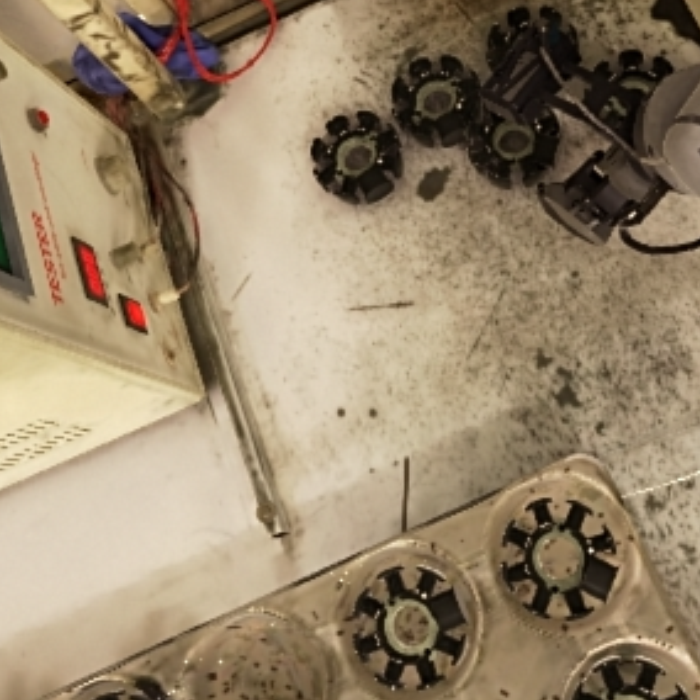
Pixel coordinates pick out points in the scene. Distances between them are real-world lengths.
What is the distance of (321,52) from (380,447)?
14.92 inches

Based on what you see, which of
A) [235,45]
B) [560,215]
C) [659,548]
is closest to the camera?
[560,215]

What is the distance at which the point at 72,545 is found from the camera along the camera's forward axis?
902mm

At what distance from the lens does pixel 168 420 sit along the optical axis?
2.960 feet

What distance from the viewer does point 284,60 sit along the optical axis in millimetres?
944

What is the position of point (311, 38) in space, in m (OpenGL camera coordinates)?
(-0.038, 0.305, -0.942)

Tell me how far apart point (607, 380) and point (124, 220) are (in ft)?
1.409

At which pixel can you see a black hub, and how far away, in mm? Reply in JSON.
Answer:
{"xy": [378, 163], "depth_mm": 874}

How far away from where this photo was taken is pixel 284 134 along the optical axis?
92.9 centimetres

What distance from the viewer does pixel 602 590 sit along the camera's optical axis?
0.733 m

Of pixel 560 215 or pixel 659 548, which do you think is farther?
pixel 659 548

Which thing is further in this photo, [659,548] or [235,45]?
[235,45]

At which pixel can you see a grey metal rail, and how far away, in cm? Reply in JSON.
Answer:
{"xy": [203, 299], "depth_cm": 88.9}

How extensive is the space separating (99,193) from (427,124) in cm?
28.9

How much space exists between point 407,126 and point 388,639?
43.2 cm

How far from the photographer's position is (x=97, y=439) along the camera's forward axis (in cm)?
88.7

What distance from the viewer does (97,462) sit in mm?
911

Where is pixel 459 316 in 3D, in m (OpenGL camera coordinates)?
(0.094, 0.030, -0.854)

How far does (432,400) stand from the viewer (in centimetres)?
84.7
